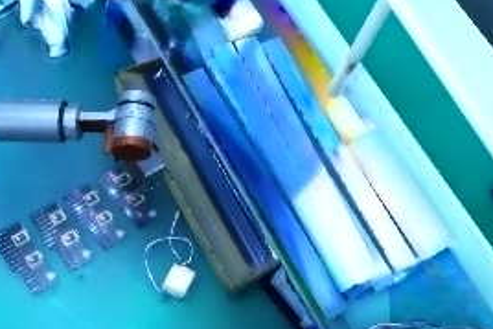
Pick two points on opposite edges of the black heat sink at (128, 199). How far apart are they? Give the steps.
True size ≈ 15.4 cm
Edge pixels: (108, 170), (147, 226)
Size in pixels = √((147 - 108)² + (226 - 170)²) = 68 px
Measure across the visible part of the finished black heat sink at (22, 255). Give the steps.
True size ≈ 15.3 cm
Edge pixels: (5, 229), (45, 290)
Size in pixels = √((45 - 5)² + (290 - 229)²) = 73 px
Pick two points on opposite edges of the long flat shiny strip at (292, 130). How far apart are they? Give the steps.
True size ≈ 53.4 cm
Edge pixels: (245, 38), (368, 279)
Size in pixels = √((368 - 245)² + (279 - 38)²) = 271 px
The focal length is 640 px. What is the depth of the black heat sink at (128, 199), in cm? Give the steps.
Depth = focal length × true size / size in pixels = 640 × 15.4 / 68 = 144.9 cm
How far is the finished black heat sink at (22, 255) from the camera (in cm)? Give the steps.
Depth = focal length × true size / size in pixels = 640 × 15.3 / 73 = 134.1 cm
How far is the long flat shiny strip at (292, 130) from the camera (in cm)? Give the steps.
Depth = focal length × true size / size in pixels = 640 × 53.4 / 271 = 126.1 cm
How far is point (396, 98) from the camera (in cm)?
136.1
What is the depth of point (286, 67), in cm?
131.1
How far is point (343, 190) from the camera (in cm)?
122.3
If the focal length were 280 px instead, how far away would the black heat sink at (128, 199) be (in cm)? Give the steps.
Depth = focal length × true size / size in pixels = 280 × 15.4 / 68 = 63.4 cm
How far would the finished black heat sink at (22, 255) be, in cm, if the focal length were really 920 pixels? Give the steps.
Depth = focal length × true size / size in pixels = 920 × 15.3 / 73 = 192.8 cm
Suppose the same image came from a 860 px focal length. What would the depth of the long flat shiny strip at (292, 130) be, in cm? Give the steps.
Depth = focal length × true size / size in pixels = 860 × 53.4 / 271 = 169.5 cm
